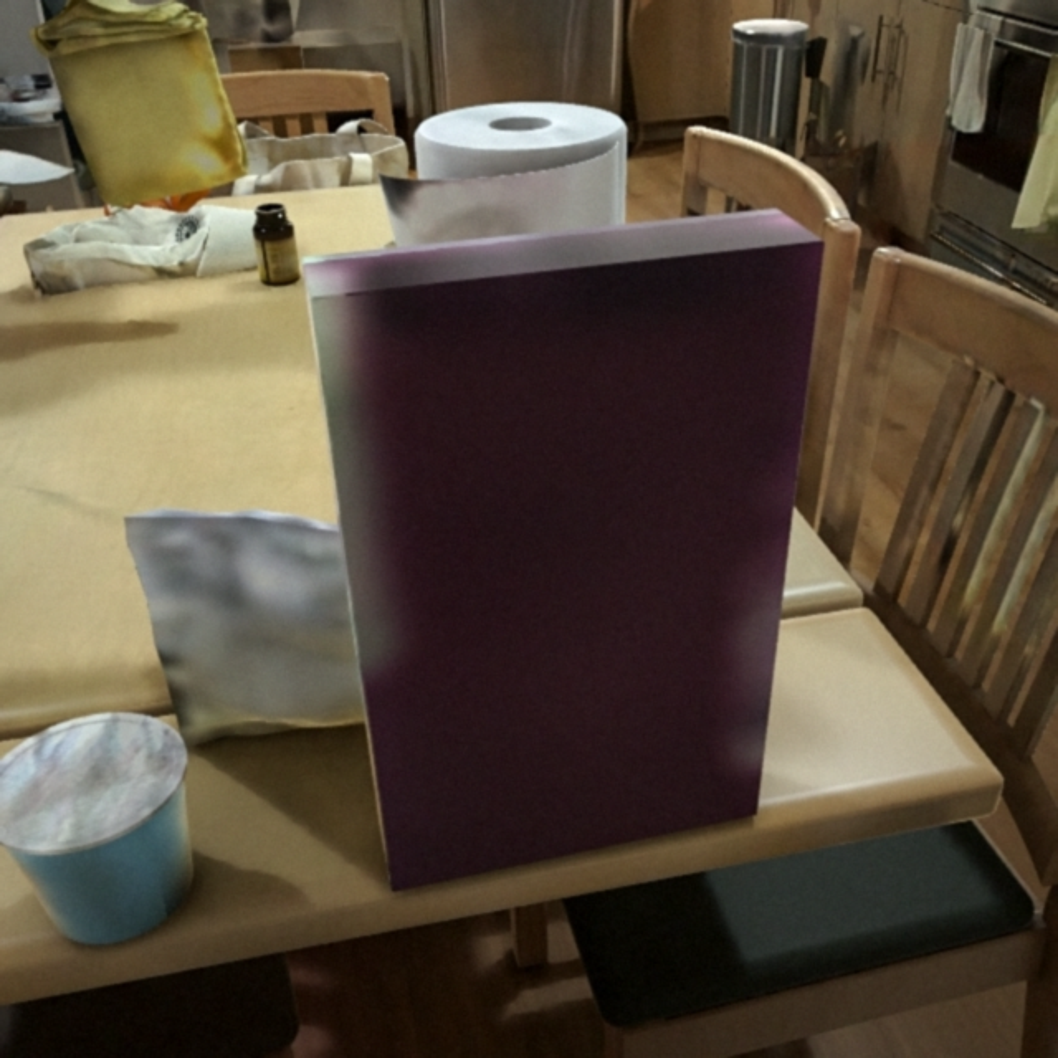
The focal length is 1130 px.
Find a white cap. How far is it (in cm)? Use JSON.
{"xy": [151, 252], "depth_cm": 134.1}
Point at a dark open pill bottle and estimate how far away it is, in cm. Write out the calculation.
Location: (273, 240)
Edges: (268, 203), (282, 285)
Size in the image = √((282 − 268)² + (285 − 203)²) = 83 px
True size ≈ 9.4 cm
Depth = focal length × true size ÷ size in the image = 1130 × 9.4 ÷ 83 = 128.0 cm
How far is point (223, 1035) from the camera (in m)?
0.84
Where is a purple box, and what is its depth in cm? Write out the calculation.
Location: (607, 657)
Edges: (345, 574), (793, 512)
Size in the image = √((793 − 345)² + (574 − 512)²) = 452 px
True size ≈ 20.2 cm
Depth = focal length × true size ÷ size in the image = 1130 × 20.2 ÷ 452 = 50.5 cm
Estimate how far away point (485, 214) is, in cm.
67.0
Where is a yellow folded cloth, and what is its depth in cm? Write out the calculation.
Location: (139, 149)
Edges: (69, 116), (217, 70)
Size in the image = √((217 − 69)² + (116 − 70)²) = 155 px
True size ≈ 16.3 cm
Depth = focal length × true size ÷ size in the image = 1130 × 16.3 ÷ 155 = 118.8 cm
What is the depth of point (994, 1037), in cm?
132.4
